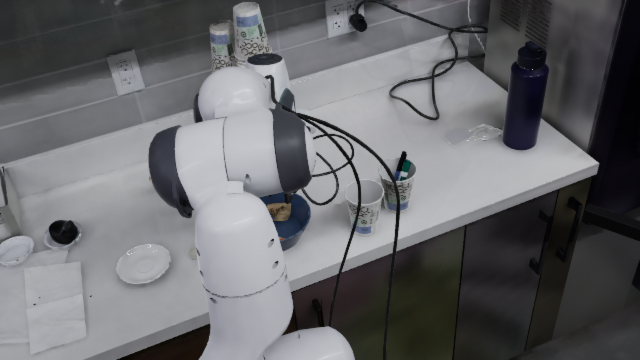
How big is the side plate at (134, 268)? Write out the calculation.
Actual size: about 12.1 cm
Opposite edges: (117, 264), (169, 264)
Size in pixels = 169 - 117 = 52 px
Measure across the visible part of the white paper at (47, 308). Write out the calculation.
Actual size: about 12.1 cm
Opposite edges: (26, 310), (83, 305)
Size in pixels = sqrt((83 - 26)^2 + (310 - 305)^2) = 57 px
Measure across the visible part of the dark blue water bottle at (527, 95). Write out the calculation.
Actual size: about 8.8 cm
Opposite edges: (508, 93), (543, 98)
Size in pixels = sqrt((543 - 508)^2 + (98 - 93)^2) = 35 px
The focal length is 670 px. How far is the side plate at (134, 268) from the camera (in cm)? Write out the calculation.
Distance = focal length * actual size / size in pixels = 670 * 12.1 / 52 = 155.9 cm
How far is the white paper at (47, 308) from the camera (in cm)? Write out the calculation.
Distance = focal length * actual size / size in pixels = 670 * 12.1 / 57 = 142.2 cm
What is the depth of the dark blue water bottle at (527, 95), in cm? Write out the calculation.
Distance = focal length * actual size / size in pixels = 670 * 8.8 / 35 = 168.5 cm
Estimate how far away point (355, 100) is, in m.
2.005
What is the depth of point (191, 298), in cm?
145.7
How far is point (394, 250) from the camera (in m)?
1.036
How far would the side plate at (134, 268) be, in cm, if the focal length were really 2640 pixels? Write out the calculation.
Distance = focal length * actual size / size in pixels = 2640 * 12.1 / 52 = 614.3 cm
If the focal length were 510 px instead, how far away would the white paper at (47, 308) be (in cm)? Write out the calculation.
Distance = focal length * actual size / size in pixels = 510 * 12.1 / 57 = 108.3 cm
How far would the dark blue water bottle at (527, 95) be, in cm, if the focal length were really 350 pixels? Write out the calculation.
Distance = focal length * actual size / size in pixels = 350 * 8.8 / 35 = 88.0 cm
